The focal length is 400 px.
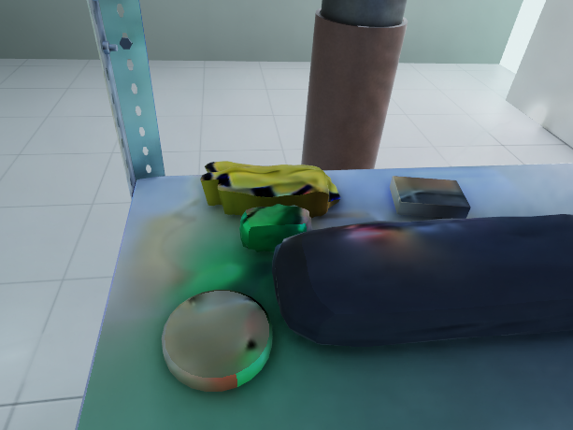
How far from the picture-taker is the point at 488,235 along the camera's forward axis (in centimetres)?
38.1

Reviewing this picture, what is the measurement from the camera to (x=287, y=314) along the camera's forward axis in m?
0.319

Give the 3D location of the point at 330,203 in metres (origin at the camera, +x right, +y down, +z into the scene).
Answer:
(0.051, -0.013, 0.464)

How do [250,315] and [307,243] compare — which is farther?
[307,243]

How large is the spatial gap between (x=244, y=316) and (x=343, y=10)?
1.971ft

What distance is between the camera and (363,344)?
0.313 m

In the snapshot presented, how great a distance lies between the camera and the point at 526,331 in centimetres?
32.9

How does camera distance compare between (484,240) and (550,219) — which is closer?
(484,240)

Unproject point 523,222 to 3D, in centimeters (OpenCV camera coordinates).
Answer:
(23.6, 0.8, 39.9)

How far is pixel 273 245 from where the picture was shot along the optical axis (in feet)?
1.296

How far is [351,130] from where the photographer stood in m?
0.827

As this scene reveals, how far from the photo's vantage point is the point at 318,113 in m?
0.837

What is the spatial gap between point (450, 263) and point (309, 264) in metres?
0.123

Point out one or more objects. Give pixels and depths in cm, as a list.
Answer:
- small carton (440,205): 45.9 cm
- round beige lid (222,335): 31.2 cm
- dark rounded slab (482,266): 34.3 cm

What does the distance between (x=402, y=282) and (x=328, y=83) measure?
554 millimetres

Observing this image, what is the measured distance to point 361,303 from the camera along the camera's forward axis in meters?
0.310

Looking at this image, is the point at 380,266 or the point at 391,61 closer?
the point at 380,266

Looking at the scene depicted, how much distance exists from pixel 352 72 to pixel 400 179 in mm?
342
